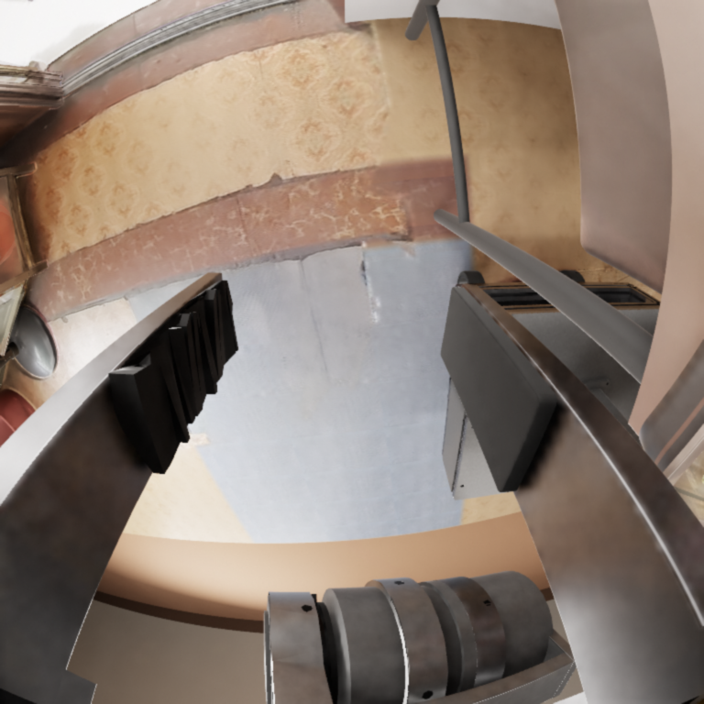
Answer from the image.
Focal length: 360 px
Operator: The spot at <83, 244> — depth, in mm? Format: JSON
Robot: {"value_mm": 898}
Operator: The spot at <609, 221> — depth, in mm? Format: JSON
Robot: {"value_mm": 278}
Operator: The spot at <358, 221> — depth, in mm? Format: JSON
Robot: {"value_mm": 905}
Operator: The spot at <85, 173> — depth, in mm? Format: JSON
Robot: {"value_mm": 788}
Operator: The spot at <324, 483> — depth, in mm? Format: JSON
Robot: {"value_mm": 1400}
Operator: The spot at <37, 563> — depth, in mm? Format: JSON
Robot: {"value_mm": 21}
